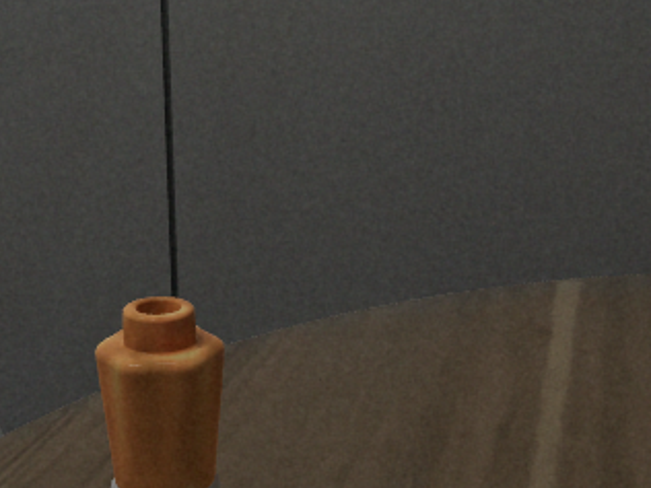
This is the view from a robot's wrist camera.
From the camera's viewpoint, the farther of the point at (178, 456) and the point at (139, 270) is the point at (139, 270).
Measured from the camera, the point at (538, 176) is 105.7 cm away.
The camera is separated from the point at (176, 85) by 114.2 cm.
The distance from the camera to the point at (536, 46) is 102.9 cm.
